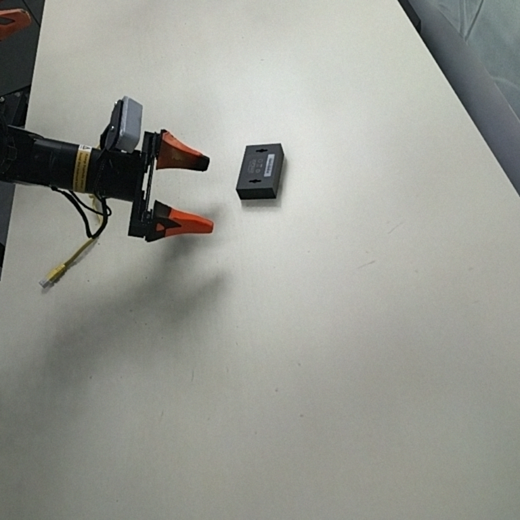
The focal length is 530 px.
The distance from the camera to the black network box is 72 centimetres.
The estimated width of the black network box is 6 centimetres.
